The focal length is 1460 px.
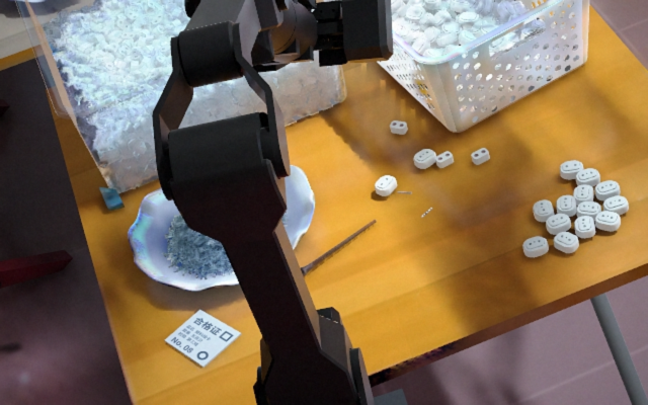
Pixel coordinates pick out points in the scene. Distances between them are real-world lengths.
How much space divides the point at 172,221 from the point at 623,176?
452 mm

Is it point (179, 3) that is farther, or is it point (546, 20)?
point (179, 3)

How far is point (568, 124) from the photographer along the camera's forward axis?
1.464 m

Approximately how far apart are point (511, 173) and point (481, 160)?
3.5 cm

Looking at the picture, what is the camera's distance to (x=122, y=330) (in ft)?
4.585

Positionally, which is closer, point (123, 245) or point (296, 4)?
point (296, 4)

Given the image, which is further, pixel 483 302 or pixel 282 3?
pixel 483 302

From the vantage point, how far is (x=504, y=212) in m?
1.396

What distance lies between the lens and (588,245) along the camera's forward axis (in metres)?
1.341

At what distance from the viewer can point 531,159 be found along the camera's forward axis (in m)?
1.440

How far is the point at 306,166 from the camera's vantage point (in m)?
1.507

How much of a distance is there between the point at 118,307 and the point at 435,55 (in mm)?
429

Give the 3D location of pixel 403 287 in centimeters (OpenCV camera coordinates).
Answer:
(7.4, 7.9, 135.6)

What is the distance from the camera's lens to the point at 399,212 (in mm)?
1428

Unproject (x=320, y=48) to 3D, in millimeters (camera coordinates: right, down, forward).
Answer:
(-3, -141, 1328)

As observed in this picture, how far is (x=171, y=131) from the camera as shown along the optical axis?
96.2 centimetres

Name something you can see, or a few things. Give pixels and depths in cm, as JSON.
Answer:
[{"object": "white paper card", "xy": [212, 334], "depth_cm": 136.4}, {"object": "white scalloped plate", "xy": [143, 235], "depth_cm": 146.0}, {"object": "white perforated basket", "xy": [452, 114], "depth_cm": 146.8}]

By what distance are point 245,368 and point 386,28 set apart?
0.333 m
